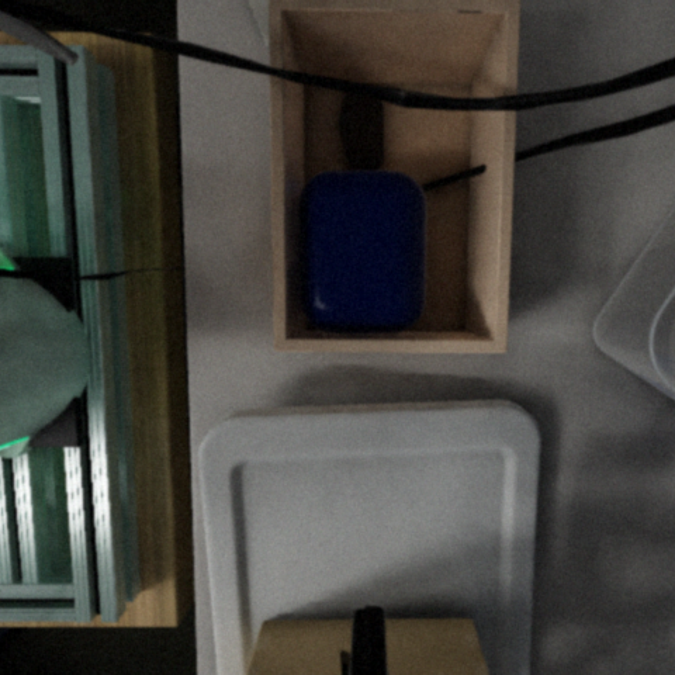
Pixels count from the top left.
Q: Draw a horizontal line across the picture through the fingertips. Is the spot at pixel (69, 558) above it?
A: yes
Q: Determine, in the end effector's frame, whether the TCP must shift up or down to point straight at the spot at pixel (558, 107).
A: up
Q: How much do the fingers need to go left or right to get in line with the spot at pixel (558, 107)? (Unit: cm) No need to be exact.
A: 12 centimeters right
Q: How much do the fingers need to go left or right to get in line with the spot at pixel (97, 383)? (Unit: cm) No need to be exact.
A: 25 centimeters left
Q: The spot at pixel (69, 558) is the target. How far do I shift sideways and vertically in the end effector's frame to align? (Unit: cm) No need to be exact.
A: 32 centimeters left; 16 centimeters down
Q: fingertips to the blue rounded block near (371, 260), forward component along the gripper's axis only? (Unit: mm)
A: 78 millimeters
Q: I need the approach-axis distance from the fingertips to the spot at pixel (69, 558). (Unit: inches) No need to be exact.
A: 10 inches
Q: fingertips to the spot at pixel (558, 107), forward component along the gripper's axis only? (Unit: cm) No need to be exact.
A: 14 centimeters
